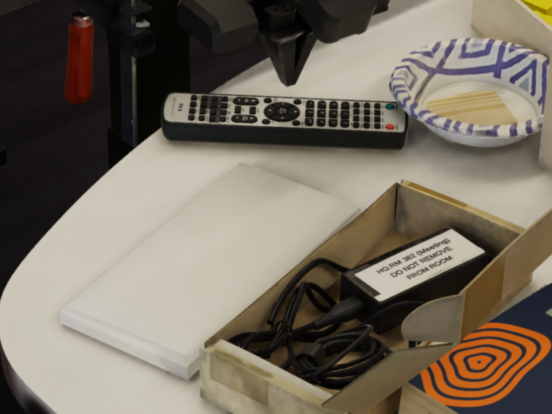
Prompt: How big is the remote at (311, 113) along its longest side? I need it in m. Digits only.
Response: 0.20

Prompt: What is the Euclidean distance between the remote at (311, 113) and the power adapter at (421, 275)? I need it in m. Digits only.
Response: 0.25

